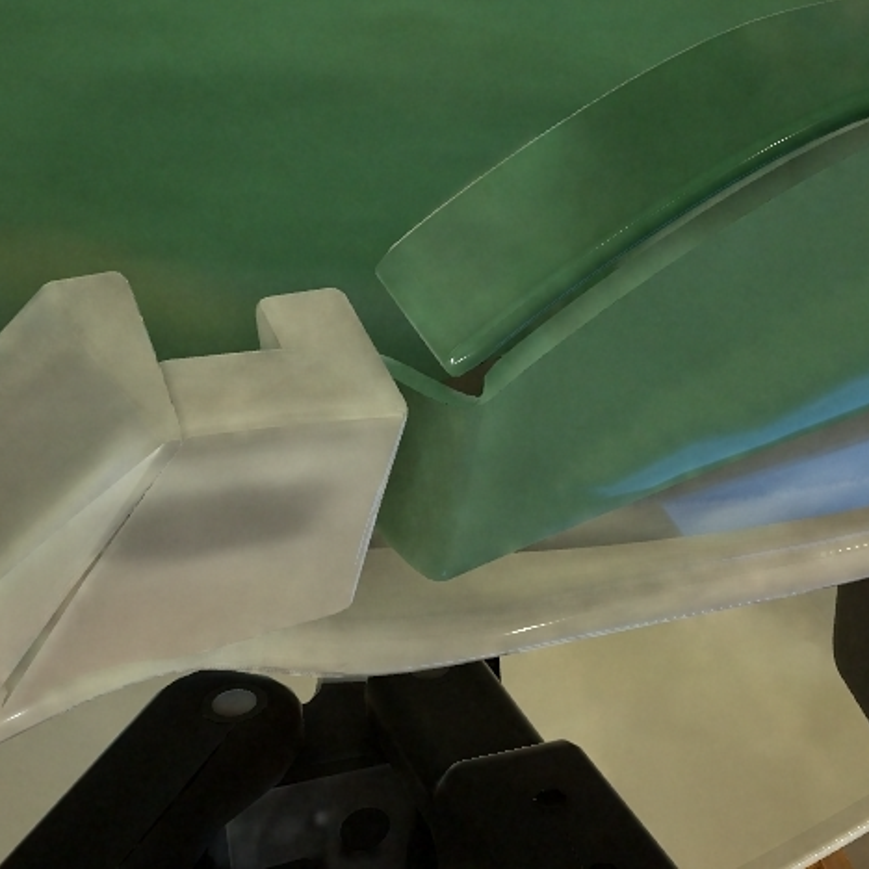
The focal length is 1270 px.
Q1. For a straight-on approach to point (823, 790), what lateral and vertical repositioning does the gripper need first? Roughly is fine. Reply in plain English.
A1. Jog 2in right and 3in down.

Q2. Is the gripper going to be short of point (67, 765) even after moving 1in in the direction it points? Yes or no?
A2. Yes

Q3. Robot self-check: advance 2in in gripper direction; still short of point (823, 790)? Yes or no?
A3. Yes

Q4. Calculate the tool-frame translation, excluding approach, that aligns the gripper with point (67, 765). Roughly is fine. Reply in plain English.
A4. 4in left and 3in down, then it's aligned.

